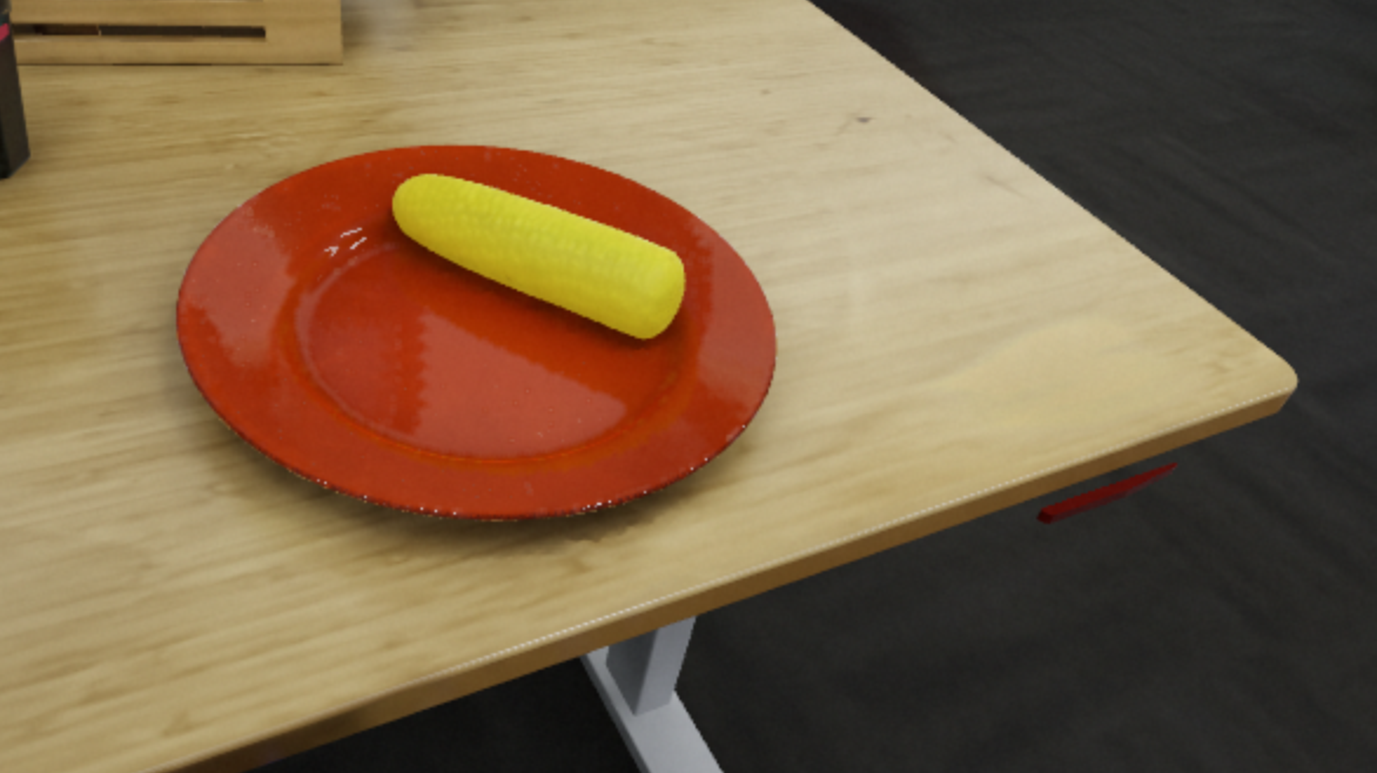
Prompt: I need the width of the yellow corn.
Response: 42 mm.

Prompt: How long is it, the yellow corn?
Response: 146 mm.

